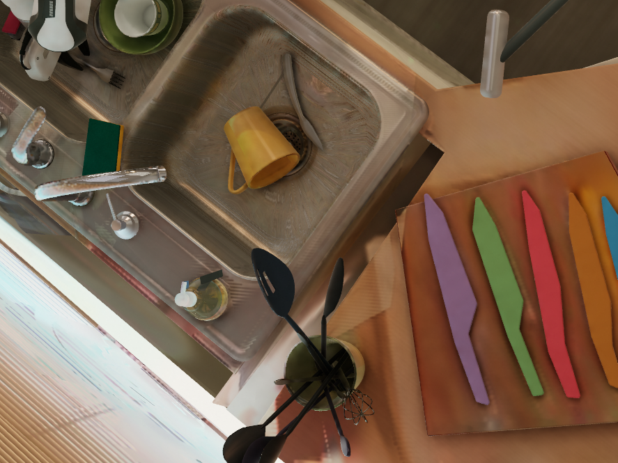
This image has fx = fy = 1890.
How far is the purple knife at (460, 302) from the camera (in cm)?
307.5
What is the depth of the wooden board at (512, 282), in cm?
306.5
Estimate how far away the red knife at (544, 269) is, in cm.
303.7
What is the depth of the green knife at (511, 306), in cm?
305.0
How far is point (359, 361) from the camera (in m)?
3.12
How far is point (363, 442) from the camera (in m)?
3.17
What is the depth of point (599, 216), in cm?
302.2
